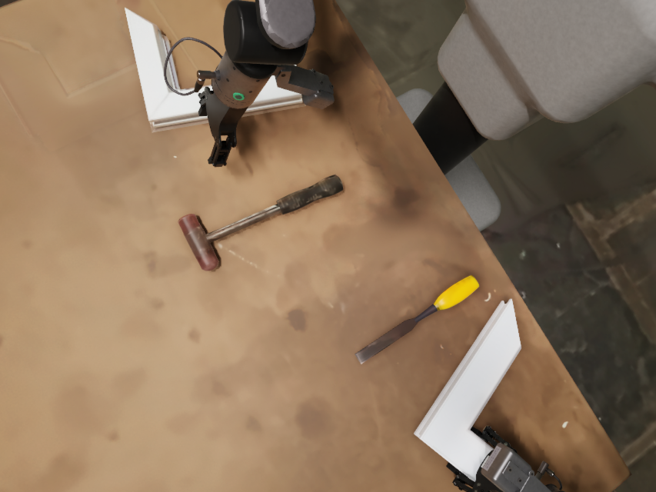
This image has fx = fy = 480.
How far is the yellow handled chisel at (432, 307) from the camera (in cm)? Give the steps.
Physical size ≈ 23.9 cm
Endpoints: (356, 355), (476, 280)
Size in the image = √((476 − 356)² + (355 − 280)²) = 142 px
Depth = focal length × physical size ÷ size in the image = 480 × 23.9 ÷ 142 = 80.8 cm
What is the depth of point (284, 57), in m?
0.510
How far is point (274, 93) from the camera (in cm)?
80.0
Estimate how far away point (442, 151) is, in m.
0.922
